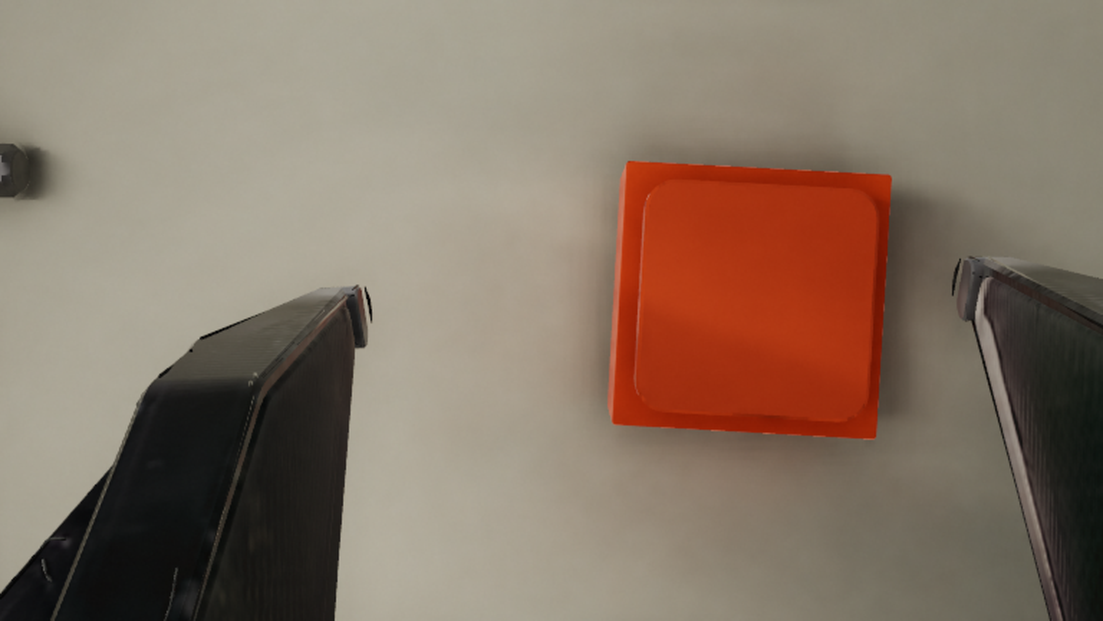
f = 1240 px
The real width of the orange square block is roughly 32 mm.
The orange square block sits 141 mm from the camera.
